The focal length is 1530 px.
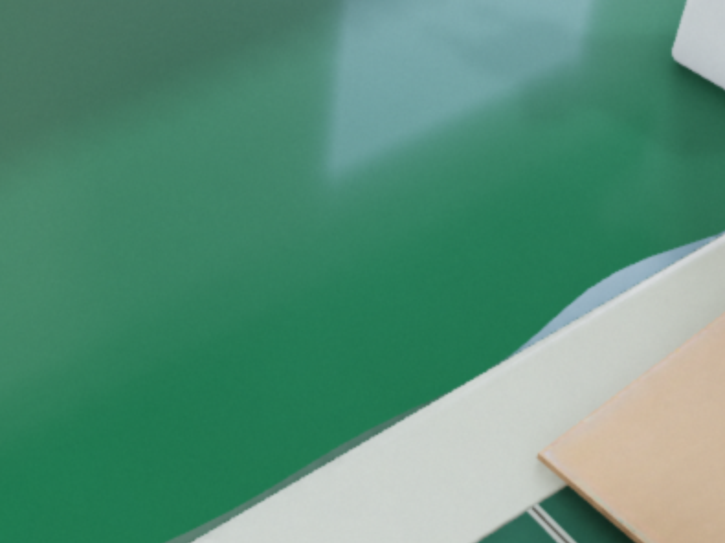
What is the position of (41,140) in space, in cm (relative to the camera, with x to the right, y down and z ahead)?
(-10.3, -4.2, 49.1)

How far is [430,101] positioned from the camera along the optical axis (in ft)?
1.698

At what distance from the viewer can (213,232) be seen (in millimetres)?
469

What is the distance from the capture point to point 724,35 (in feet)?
1.702

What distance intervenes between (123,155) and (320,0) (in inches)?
4.10

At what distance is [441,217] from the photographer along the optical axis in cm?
48.1

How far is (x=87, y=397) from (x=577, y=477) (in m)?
0.136

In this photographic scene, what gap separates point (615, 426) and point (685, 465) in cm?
2.1

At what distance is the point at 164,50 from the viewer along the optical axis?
1.724 ft

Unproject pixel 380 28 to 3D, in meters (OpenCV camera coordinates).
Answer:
(0.006, -0.085, 0.542)

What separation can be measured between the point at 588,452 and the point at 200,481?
104mm

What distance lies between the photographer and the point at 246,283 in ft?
1.496

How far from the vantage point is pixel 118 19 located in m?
0.535

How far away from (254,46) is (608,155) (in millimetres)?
126

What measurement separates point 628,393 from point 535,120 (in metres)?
0.123

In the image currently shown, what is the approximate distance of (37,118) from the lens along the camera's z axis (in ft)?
1.633

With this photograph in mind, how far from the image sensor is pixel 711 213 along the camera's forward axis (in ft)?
1.612

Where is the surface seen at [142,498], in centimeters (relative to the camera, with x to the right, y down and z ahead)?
(-5.8, 6.0, 40.1)
